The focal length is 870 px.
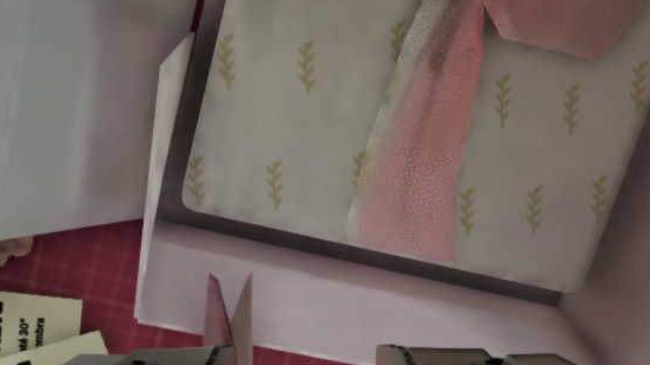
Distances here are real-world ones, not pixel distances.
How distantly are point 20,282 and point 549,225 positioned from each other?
19.3 centimetres

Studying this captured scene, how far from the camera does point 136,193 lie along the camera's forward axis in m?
0.30

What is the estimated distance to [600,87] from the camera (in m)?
0.29

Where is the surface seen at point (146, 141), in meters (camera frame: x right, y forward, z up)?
(-0.062, 0.298, 0.014)

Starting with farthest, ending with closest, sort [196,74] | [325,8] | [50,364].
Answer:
1. [50,364]
2. [196,74]
3. [325,8]

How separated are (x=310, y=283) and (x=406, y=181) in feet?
0.16

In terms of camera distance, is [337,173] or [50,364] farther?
[50,364]

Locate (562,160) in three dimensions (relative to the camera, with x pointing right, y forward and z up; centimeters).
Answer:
(8.1, 30.0, 0.7)

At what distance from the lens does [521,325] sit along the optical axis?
31.6cm

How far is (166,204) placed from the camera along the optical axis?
31.3 centimetres

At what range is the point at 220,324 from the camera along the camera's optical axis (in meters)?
0.24

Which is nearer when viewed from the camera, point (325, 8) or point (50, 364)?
point (325, 8)

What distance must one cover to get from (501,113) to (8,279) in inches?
7.36

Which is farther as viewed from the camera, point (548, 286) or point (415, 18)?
point (548, 286)

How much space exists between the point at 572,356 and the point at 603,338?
0.046 ft

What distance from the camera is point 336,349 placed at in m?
0.26

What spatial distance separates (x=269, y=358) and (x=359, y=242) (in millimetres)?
71

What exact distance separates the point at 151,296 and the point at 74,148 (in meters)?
0.05

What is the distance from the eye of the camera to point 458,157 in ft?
0.96

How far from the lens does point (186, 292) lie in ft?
0.89

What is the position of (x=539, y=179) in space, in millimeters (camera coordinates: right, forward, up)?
(73, 301, 1)

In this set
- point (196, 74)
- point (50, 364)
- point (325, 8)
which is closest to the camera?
point (325, 8)

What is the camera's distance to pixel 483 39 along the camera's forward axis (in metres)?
0.28
